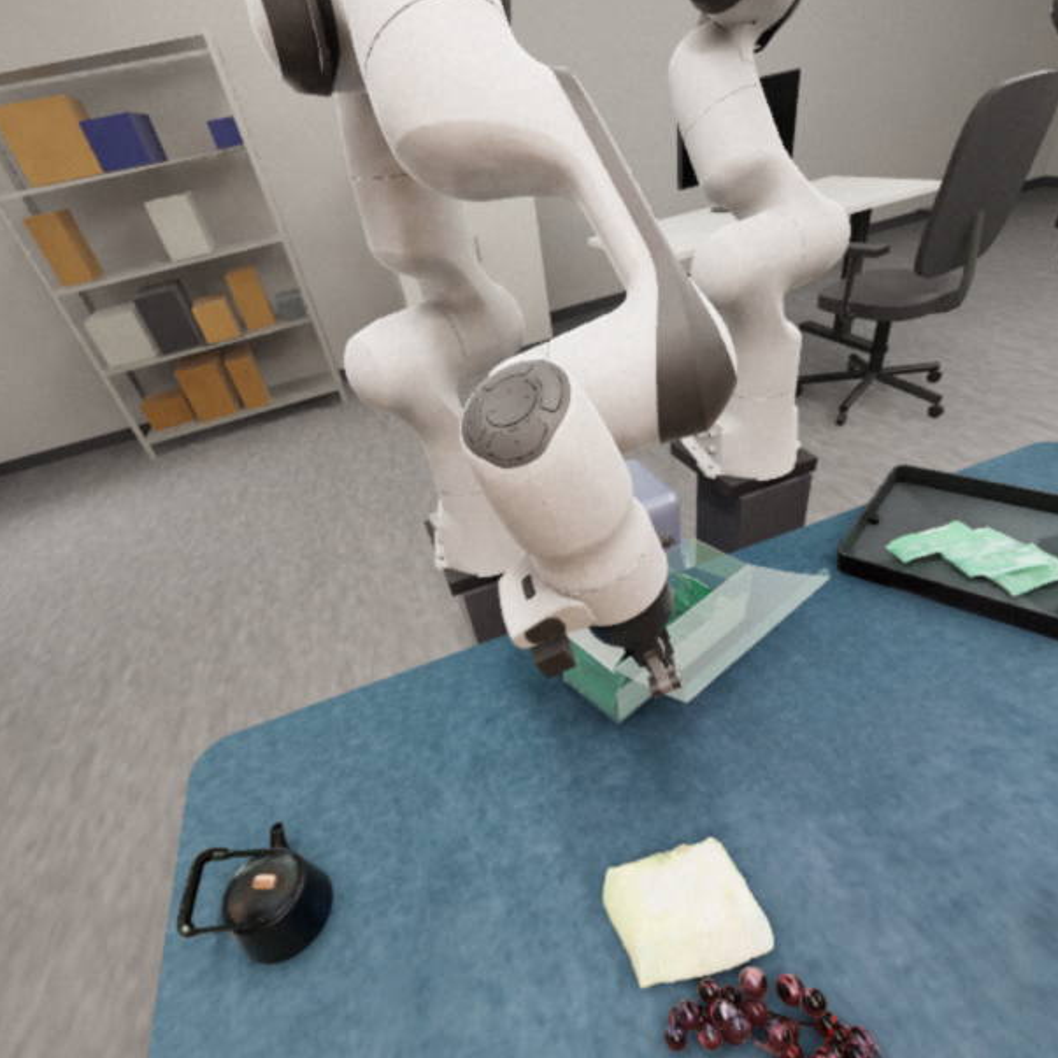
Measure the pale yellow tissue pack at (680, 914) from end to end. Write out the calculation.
Actual span ~ 12.0 cm
Edge pixels: (619, 935), (750, 892)
Span in the image = sqrt((750 - 619)**2 + (935 - 892)**2) = 138 px
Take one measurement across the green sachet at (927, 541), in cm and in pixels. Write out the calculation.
Actual span ~ 11.6 cm
Edge pixels: (892, 552), (972, 529)
Span in the image = sqrt((972 - 892)**2 + (552 - 529)**2) = 83 px
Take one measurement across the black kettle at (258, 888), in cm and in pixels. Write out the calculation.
Actual span ~ 13.5 cm
Edge pixels: (191, 866), (329, 913)
Span in the image = sqrt((329 - 191)**2 + (913 - 866)**2) = 146 px
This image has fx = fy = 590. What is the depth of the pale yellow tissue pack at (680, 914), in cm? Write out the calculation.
Depth = focal length * actual span / span in the image = 590 * 12.0 / 138 = 51.3 cm
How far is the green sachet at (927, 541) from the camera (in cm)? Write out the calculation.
Depth = focal length * actual span / span in the image = 590 * 11.6 / 83 = 82.5 cm
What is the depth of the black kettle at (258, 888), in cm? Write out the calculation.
Depth = focal length * actual span / span in the image = 590 * 13.5 / 146 = 54.6 cm
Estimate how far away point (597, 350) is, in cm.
38.2
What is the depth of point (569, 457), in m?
0.320
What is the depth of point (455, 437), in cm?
78.6
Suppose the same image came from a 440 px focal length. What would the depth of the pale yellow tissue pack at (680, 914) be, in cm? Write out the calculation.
Depth = focal length * actual span / span in the image = 440 * 12.0 / 138 = 38.3 cm
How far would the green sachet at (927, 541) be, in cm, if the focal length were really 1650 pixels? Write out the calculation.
Depth = focal length * actual span / span in the image = 1650 * 11.6 / 83 = 230.6 cm
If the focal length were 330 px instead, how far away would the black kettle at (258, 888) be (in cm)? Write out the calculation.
Depth = focal length * actual span / span in the image = 330 * 13.5 / 146 = 30.5 cm
